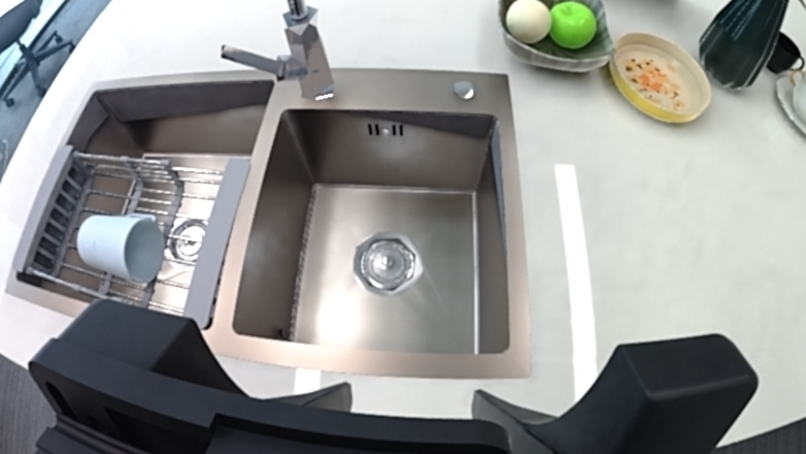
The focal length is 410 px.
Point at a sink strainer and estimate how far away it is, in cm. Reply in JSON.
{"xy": [378, 261], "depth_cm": 64.7}
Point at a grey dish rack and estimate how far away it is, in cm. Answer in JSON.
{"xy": [194, 307], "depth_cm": 39.8}
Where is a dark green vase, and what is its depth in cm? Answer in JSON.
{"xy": [746, 26], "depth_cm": 49.6}
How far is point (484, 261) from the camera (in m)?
0.590
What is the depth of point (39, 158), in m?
0.499
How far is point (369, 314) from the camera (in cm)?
60.3
